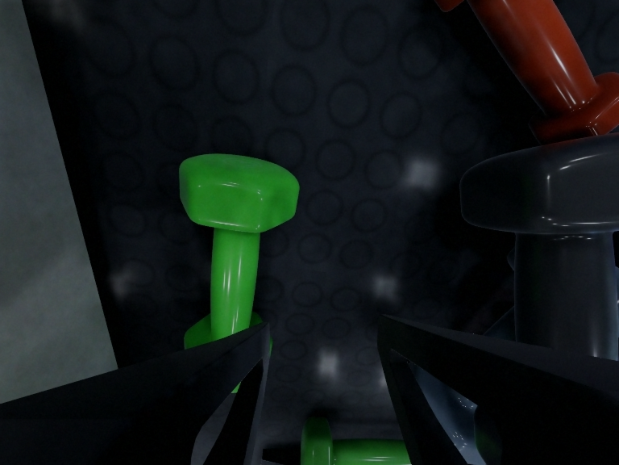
The green dumbbell @ (257, 199) is at a depth of 117 mm.
The distance of the spot at pixel (330, 229) from the green dumbbell @ (257, 199) is about 85 mm.
From the viewpoint of this photo, the spot at pixel (330, 229) is 191 mm away.
Depth comparison of the spot at pixel (172, 139) and the spot at pixel (12, 211): the farther is the spot at pixel (172, 139).
The spot at pixel (72, 294) has a depth from the camera of 118 mm.
From the spot at pixel (329, 386) to the spot at pixel (272, 217) it is 228 mm.
The segment joining the spot at pixel (72, 294) and the spot at pixel (172, 139) has a length of 100 mm.
